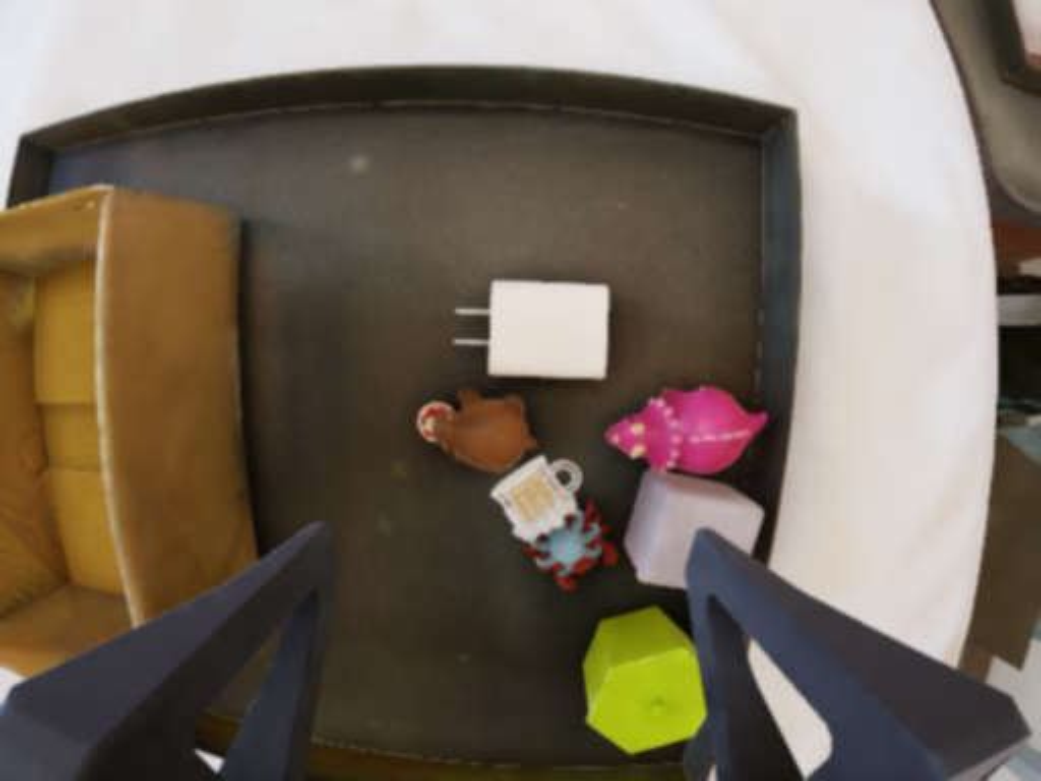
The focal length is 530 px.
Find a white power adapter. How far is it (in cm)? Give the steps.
Position in the image: (517, 326)
Edge pixels: (529, 376), (532, 283)
Size in pixels = sqrt((532 - 529)^2 + (376 - 283)^2) = 93 px
Physical size ≈ 3.5 cm
Distance from the camera = focal length * physical size / size in pixels = 530 * 3.5 / 93 = 19.9 cm
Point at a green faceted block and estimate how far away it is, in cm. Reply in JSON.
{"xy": [635, 635], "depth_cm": 20.1}
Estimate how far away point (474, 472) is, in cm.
21.7
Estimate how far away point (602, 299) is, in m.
0.194
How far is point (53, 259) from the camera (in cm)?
18.6
